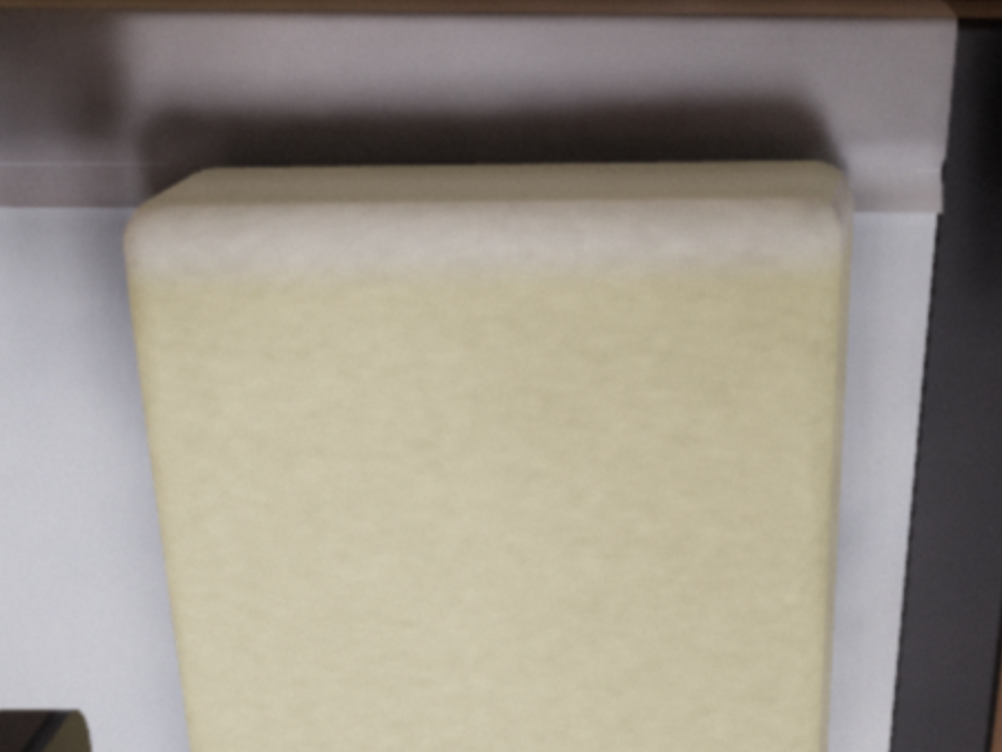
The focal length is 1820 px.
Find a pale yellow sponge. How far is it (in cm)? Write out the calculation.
Location: (380, 514)
Edge pixels: (167, 588), (836, 577)
Apparent size = √((836 − 167)² + (588 − 577)²) = 669 px
Actual size ≈ 7.2 cm
Depth = focal length × actual size ÷ apparent size = 1820 × 7.2 ÷ 669 = 19.6 cm
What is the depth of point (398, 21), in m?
0.187
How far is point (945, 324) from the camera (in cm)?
20.4
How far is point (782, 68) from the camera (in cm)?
19.0
